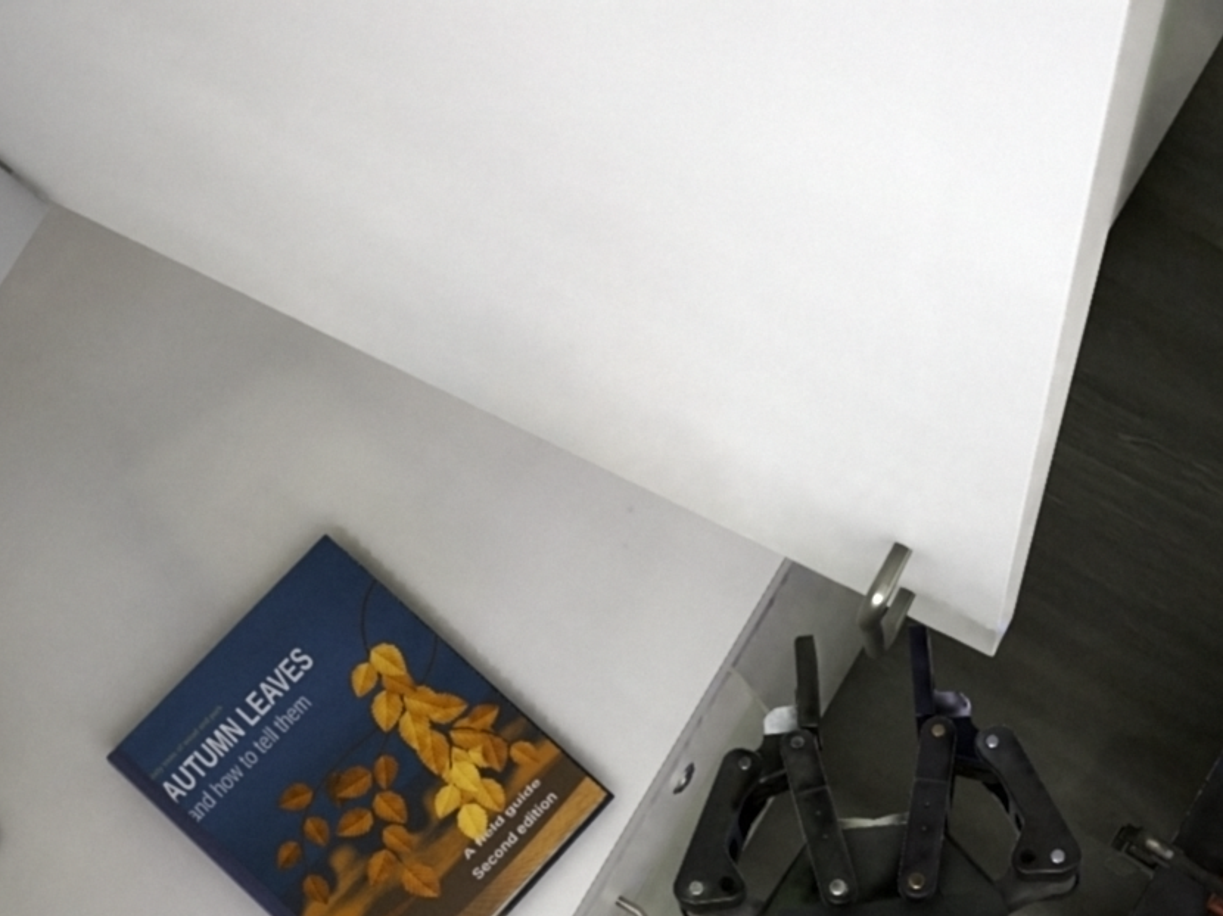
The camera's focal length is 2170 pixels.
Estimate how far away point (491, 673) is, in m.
1.37
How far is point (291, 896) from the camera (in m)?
1.32
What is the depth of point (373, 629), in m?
1.33
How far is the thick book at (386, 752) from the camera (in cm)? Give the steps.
True span: about 19.4 cm
Endpoints: (249, 898), (471, 664)
Span in pixels = sqrt((471 - 249)^2 + (898 - 664)^2) = 323 px
Distance = focal length * true span / span in pixels = 2170 * 19.4 / 323 = 130.3 cm
